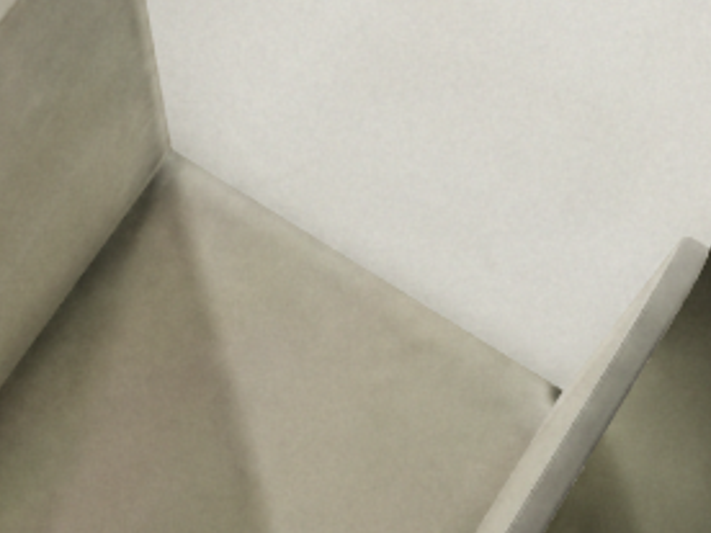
- Tell me if pixel (524, 168) is nearer to the camera than 100 centimeters.
- Yes.
- If I'm looking through this camera, how far away is pixel (367, 482), in cm?
- 40.4 centimeters.
- Is the camera more than 100 centimeters away from pixel (202, 325)?
- No.
- How far away does pixel (194, 490) sit from the point where this was shot, in cm?
- 40.1 centimeters.
- Pixel (521, 297) is how far from the camera, in cm?
- 42.6 centimeters.
- So how far away from us is pixel (555, 215) in this picture, in cm?
- 43.4 centimeters.
- Depth to pixel (325, 109), please. Measure in cm.
- 43.9 centimeters.
